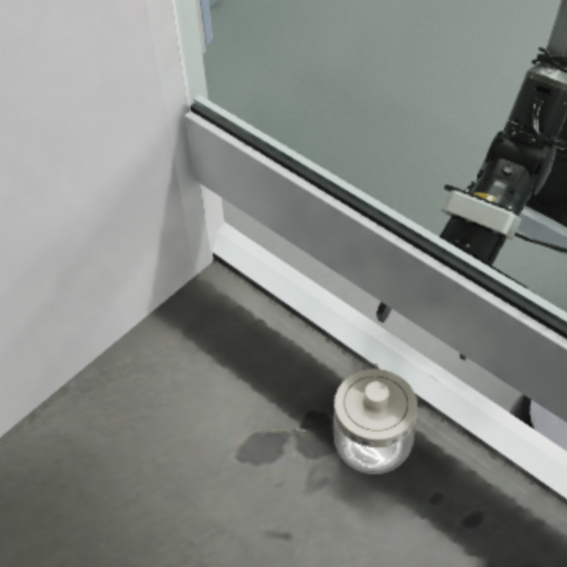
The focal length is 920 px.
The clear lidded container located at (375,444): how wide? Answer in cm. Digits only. 7.7
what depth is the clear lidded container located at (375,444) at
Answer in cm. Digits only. 85.9
